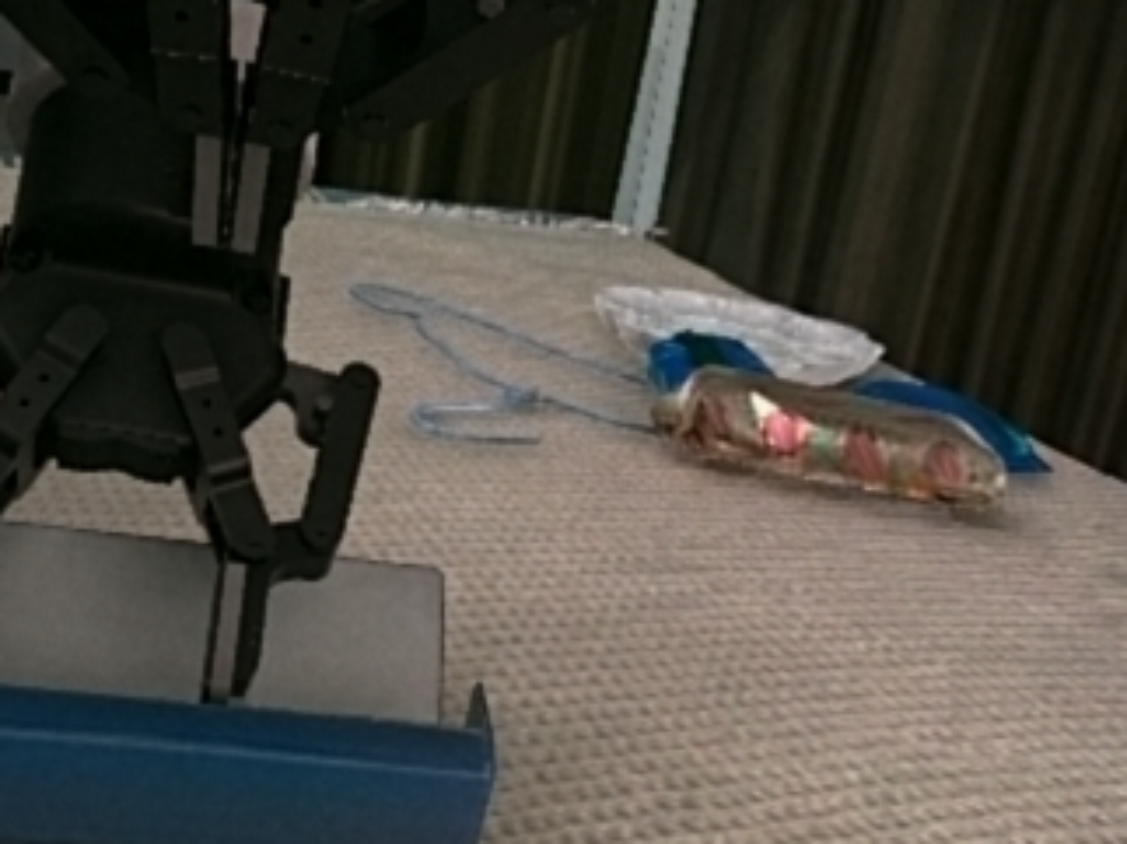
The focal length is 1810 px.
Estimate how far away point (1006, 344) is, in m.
1.505
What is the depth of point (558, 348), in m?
1.001
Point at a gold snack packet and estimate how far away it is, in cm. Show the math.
Pixel: (701, 407)
Edges: (658, 400), (1004, 469)
Span in the image = sqrt((1004 - 658)**2 + (469 - 400)**2) = 353 px
Physical span ~ 17.0 cm
Distance from the camera = focal length * physical span / span in the image = 1810 * 17.0 / 353 = 87.2 cm
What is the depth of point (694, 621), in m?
0.668
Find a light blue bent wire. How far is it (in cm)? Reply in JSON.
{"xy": [526, 397], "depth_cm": 89.4}
